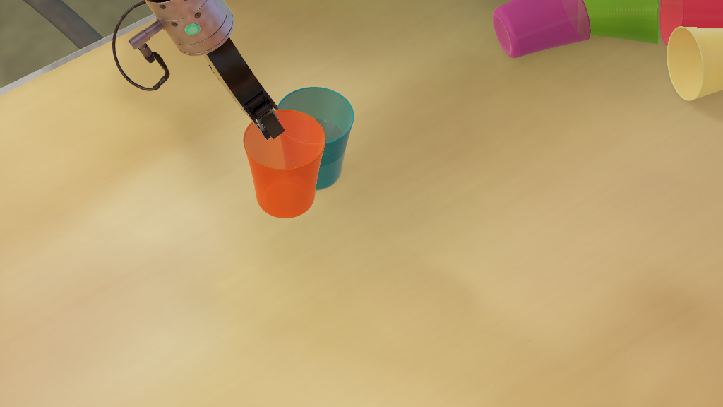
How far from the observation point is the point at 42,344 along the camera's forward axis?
2199 mm

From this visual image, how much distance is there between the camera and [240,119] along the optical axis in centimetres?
238.7

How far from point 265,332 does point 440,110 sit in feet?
1.071

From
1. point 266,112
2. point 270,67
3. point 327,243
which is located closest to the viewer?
point 266,112

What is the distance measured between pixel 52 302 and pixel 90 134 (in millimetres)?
210

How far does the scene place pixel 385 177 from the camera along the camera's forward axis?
2.344 m

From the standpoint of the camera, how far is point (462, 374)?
2.192m

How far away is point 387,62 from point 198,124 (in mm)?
207

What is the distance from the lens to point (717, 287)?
2.267 meters

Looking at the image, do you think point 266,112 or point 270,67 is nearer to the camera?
point 266,112

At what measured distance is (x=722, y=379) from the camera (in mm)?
2197

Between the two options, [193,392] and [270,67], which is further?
[270,67]

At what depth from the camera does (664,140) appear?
2.387 meters

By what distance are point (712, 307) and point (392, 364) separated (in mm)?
307

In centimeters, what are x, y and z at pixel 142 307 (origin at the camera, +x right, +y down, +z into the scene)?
(-20.2, 9.5, 223.1)

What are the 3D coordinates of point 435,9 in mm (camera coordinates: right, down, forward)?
(76, -200, 2496)

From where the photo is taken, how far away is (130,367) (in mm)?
2185
